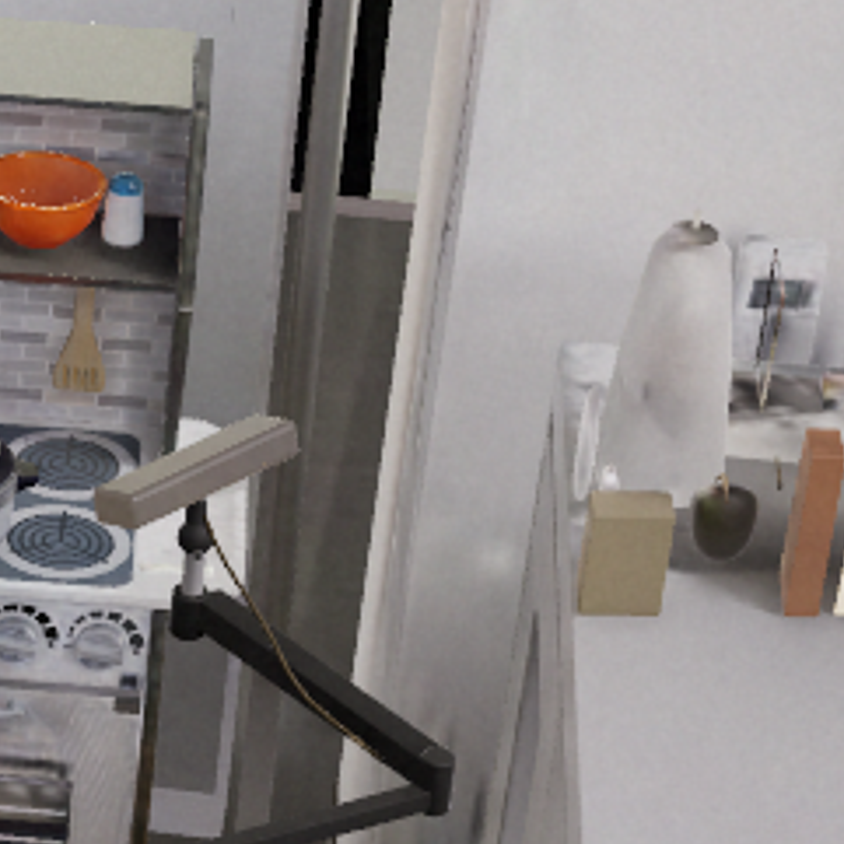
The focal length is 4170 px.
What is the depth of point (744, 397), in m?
3.315
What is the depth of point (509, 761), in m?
3.440
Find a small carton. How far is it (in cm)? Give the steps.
Position in the image: (607, 541)
Edges: (626, 491), (626, 616)
Apparent span = 616 - 491 = 125 px
Actual span ≈ 9.1 cm
Distance from the camera = focal length × actual span / apparent span = 4170 × 9.1 / 125 = 303.6 cm
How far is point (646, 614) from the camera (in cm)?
303.4
